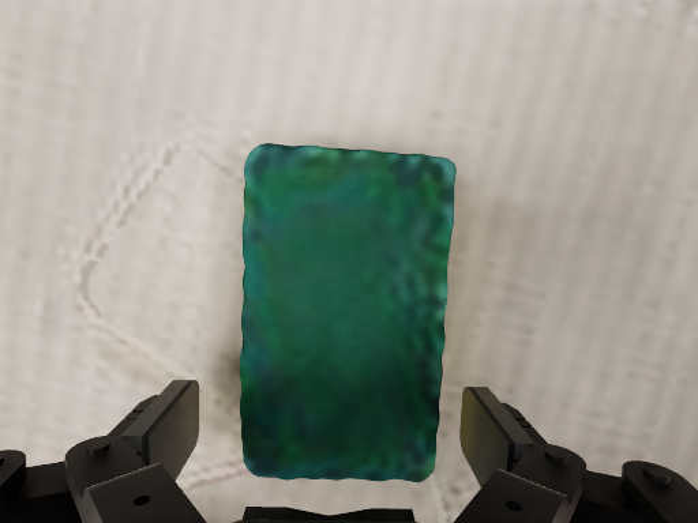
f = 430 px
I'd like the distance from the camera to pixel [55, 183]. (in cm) 15.6 cm from the camera.
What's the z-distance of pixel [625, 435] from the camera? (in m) Maybe 0.173 m.
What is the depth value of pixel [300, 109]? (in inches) Estimated at 6.1 in.
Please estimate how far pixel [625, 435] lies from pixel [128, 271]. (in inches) That's roughly 8.0 in.
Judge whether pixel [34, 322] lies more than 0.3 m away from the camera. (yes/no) No
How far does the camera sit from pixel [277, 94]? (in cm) Looks like 15.4 cm.
